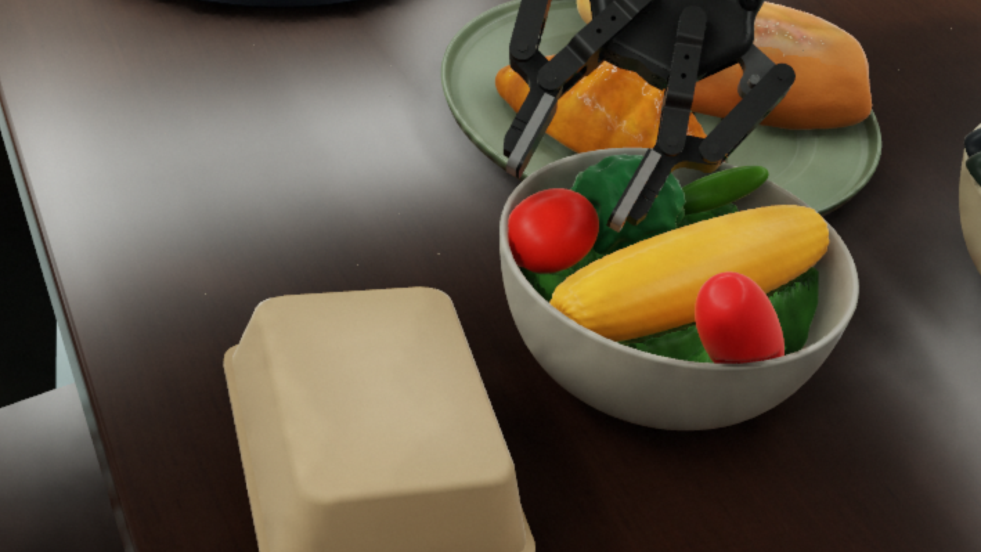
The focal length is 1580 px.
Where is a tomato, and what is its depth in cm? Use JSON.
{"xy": [565, 224], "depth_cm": 71.9}
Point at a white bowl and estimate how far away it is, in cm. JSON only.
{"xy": [624, 396], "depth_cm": 68.2}
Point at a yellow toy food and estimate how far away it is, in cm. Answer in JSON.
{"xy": [651, 298], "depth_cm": 68.4}
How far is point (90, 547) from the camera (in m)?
1.049
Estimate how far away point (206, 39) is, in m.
0.945
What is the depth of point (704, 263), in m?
0.702
